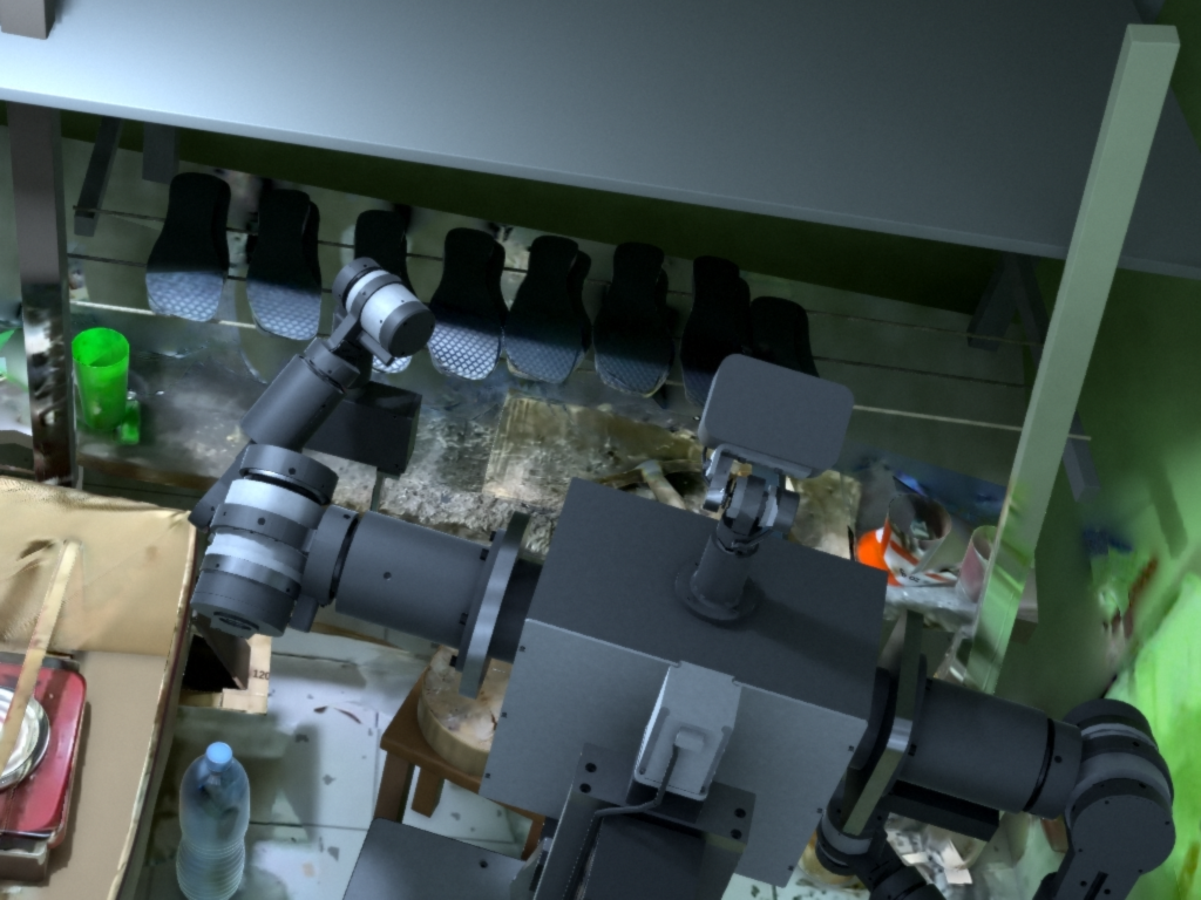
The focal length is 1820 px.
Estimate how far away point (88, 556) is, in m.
2.287
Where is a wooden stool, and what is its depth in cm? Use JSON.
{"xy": [397, 771], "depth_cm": 226.5}
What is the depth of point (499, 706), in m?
2.219
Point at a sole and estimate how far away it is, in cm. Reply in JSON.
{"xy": [276, 250], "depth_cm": 216.9}
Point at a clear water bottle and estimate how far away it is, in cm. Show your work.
Pixel: (212, 832)
Endpoints: (180, 825), (247, 829)
Size in pixels = √((247 − 180)² + (829 − 825)²) = 67 px
Physical size ≈ 8.4 cm
Distance from the camera = focal length × physical size / size in pixels = 1820 × 8.4 / 67 = 228.2 cm
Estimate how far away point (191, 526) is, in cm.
223.3
